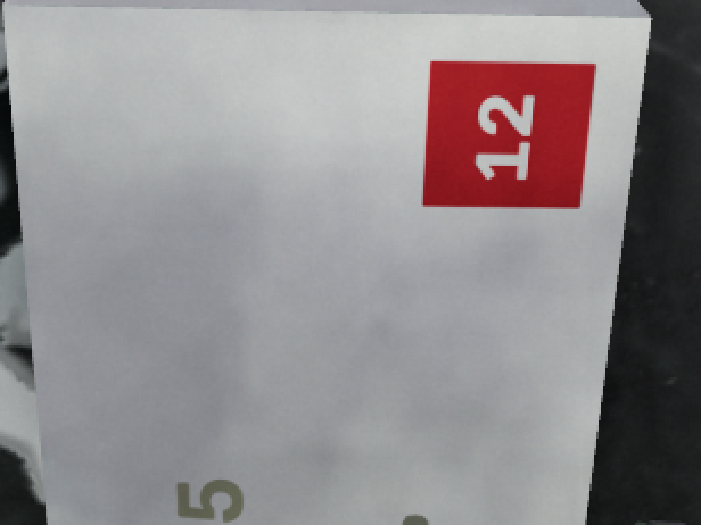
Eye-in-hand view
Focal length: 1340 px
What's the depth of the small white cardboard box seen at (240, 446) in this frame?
13.3cm.
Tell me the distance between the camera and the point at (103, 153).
11.9cm.
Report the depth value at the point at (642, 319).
16.5cm.
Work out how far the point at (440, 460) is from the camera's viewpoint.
13.5cm.
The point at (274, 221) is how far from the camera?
12.3cm.
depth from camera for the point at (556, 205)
12.3cm.
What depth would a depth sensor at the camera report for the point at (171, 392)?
13.0cm.
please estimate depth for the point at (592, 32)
11.6cm.
